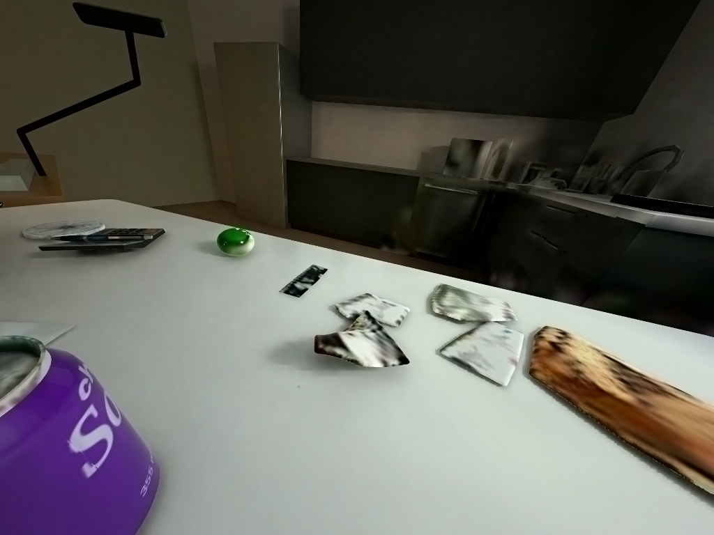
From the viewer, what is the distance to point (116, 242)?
1.214 ft

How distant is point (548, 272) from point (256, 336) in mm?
1368

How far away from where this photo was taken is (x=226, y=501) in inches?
5.39

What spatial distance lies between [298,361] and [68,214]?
2.407 ft

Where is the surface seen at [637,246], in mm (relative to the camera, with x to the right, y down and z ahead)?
(923, -68, 696)

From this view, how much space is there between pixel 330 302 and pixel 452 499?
0.24 meters

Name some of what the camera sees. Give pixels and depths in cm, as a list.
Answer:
- curved angular fragment [367,351]: 21.8 cm
- grey-green flat slab [467,311]: 33.4 cm
- whitish flat angular slab [487,347]: 28.0 cm
- calculator [99,246]: 34.5 cm
- dark strip [298,282]: 36.8 cm
- orange-brown angular slab [615,384]: 23.3 cm

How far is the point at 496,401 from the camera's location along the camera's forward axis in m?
0.22

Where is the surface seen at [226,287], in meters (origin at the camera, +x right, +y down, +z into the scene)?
(-0.207, 0.032, 0.336)

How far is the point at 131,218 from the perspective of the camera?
542 mm

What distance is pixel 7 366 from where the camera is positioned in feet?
0.27

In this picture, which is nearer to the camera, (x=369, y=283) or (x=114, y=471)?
(x=114, y=471)

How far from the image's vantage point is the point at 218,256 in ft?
1.39

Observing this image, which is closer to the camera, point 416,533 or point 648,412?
point 416,533

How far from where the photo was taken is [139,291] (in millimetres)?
303

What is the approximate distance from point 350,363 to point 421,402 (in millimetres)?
81

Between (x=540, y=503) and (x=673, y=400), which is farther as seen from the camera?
(x=673, y=400)

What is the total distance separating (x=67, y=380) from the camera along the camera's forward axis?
0.09 m
